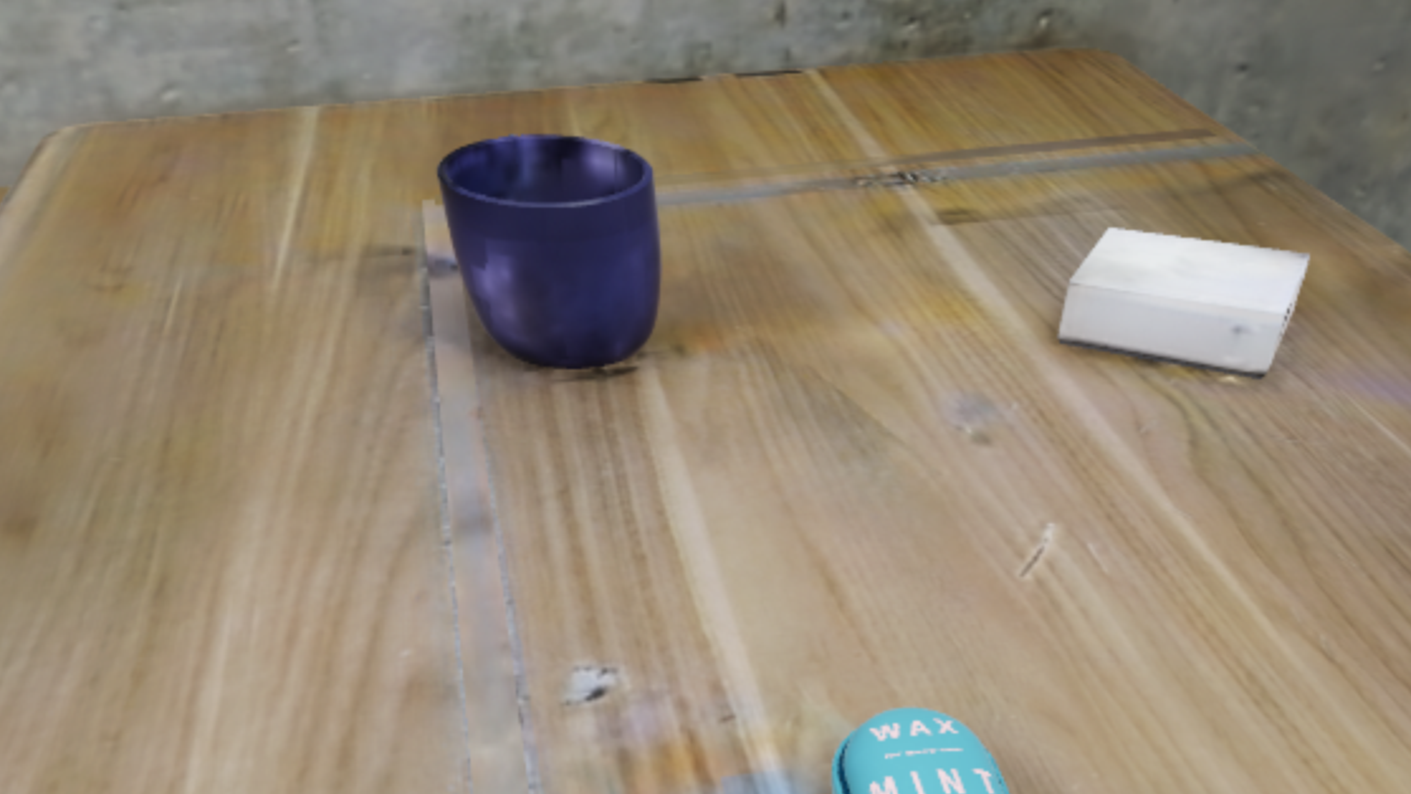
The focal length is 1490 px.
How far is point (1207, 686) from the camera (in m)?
0.468
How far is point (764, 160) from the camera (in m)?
0.889
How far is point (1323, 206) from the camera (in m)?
0.798
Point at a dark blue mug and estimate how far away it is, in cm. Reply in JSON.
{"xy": [587, 292], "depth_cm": 63.8}
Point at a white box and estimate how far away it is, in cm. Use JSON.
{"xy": [1134, 289], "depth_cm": 63.9}
